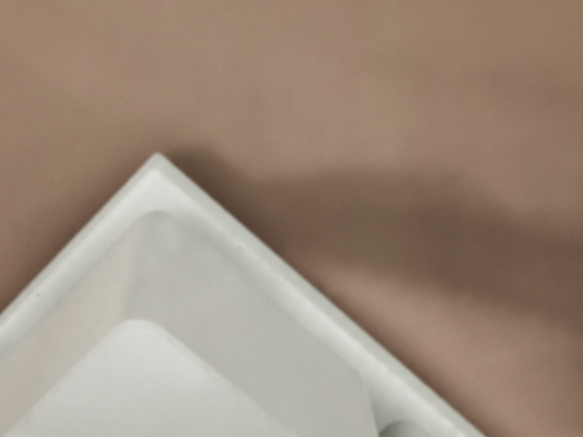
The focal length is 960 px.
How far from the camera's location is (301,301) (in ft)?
0.29

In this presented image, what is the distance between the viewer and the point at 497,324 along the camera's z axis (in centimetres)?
9.6

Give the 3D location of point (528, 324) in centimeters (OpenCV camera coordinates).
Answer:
(2.3, 1.0, 9.6)

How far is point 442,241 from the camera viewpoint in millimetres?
92

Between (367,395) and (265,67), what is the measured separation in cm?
3.3

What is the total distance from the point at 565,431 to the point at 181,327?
0.169 feet

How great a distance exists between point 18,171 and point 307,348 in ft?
0.10

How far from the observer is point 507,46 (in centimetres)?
8.5

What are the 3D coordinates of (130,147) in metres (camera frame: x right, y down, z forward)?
(-0.015, -0.007, 0.086)

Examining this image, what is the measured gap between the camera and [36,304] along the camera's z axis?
0.09m

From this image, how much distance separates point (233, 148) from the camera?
87 mm

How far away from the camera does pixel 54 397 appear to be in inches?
2.60

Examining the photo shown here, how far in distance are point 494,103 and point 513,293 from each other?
19 mm

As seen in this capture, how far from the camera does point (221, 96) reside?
8.5cm

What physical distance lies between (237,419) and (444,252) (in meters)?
0.03

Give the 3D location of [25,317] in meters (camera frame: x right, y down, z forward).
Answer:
(-0.024, 0.009, 0.086)

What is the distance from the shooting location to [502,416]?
0.328 feet
